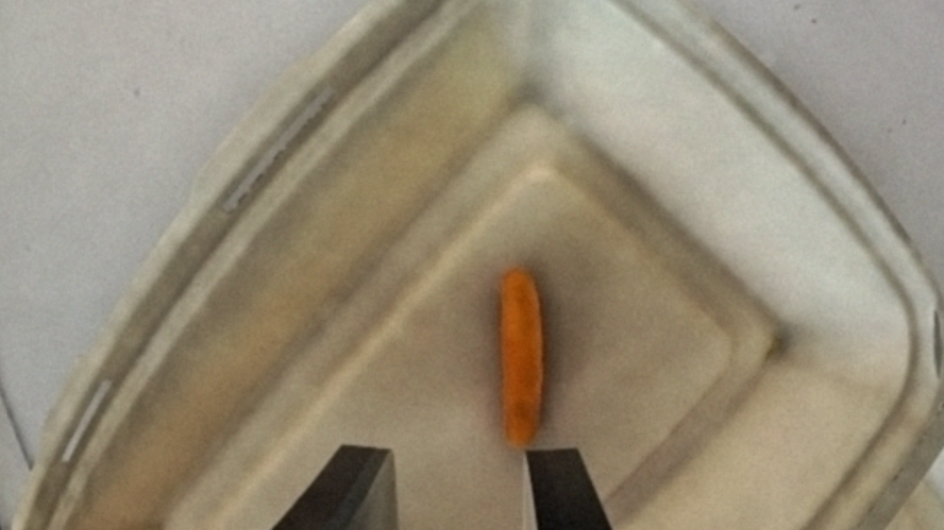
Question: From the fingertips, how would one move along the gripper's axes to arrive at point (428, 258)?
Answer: left 13mm; up 33mm; forward 71mm

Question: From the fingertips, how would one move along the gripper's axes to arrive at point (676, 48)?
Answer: right 42mm; up 78mm; forward 33mm

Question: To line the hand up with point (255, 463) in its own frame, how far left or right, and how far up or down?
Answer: left 66mm; down 29mm

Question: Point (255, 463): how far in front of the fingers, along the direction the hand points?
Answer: 71mm

